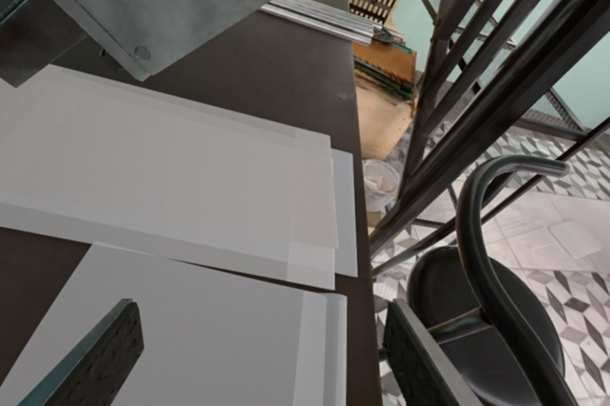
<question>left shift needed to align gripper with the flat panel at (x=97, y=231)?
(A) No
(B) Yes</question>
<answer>B</answer>
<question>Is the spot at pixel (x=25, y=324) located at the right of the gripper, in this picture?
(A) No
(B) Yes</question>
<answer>A</answer>
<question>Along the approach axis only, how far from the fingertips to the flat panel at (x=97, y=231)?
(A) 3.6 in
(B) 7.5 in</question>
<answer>A</answer>
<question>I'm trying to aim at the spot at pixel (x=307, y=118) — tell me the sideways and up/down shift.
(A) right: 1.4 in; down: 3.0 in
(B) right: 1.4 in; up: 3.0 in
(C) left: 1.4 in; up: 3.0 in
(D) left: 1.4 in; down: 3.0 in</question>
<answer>B</answer>
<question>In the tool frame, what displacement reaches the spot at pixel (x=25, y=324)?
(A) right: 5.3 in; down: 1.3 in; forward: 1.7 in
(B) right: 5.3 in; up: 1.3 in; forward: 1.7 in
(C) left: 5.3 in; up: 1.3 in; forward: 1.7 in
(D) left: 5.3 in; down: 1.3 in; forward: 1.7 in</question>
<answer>D</answer>
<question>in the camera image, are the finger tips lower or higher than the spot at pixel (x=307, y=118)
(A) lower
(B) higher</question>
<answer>A</answer>
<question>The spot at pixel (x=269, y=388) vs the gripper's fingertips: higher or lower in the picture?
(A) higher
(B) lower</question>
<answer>B</answer>
